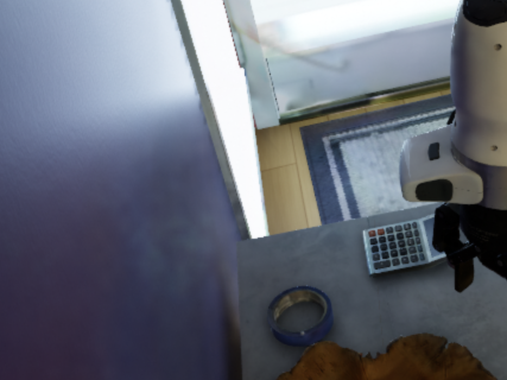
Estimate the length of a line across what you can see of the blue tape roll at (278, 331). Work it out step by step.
True size ≈ 9.2 cm
Opposite edges: (270, 327), (331, 305)
Apparent size = √((331 - 270)² + (327 - 305)²) = 65 px
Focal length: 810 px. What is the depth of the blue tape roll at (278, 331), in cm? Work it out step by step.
Distance from the camera = focal length × true size / apparent size = 810 × 9.2 / 65 = 114.6 cm
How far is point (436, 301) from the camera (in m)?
1.18
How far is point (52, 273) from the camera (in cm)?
51.1
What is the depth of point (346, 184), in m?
2.56
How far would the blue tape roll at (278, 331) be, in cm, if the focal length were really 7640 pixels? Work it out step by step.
Distance from the camera = focal length × true size / apparent size = 7640 × 9.2 / 65 = 1081.4 cm
